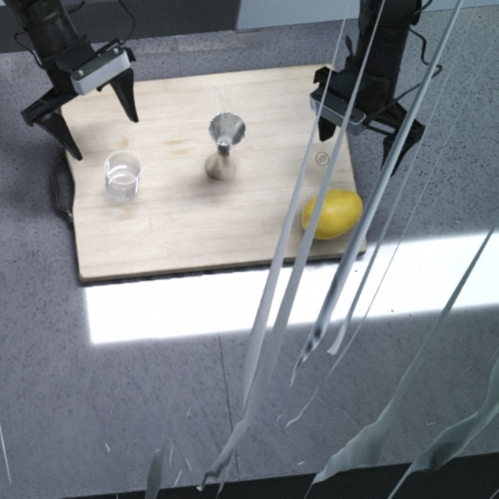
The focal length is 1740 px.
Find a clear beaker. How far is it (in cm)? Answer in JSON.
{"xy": [126, 163], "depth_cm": 226.8}
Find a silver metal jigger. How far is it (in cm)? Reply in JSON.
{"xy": [222, 161], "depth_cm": 226.5}
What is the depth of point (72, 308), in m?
2.249
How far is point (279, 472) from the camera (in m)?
2.173
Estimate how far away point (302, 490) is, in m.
2.312
